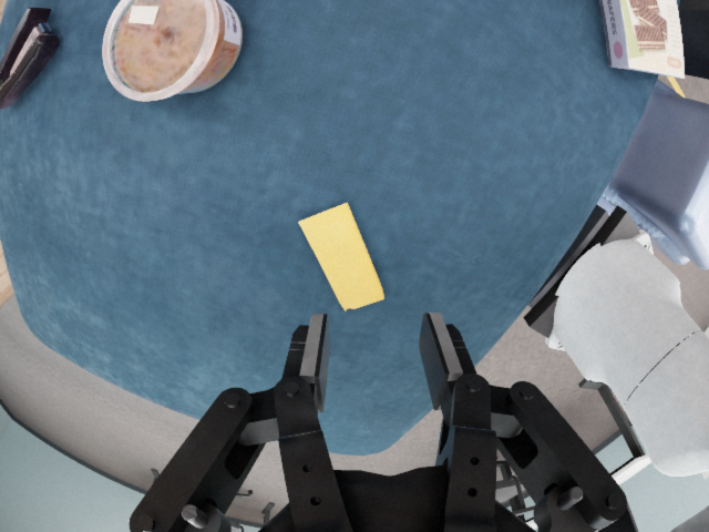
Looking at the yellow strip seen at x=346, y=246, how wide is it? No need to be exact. 4 cm
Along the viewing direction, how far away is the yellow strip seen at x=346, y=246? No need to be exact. 27 cm
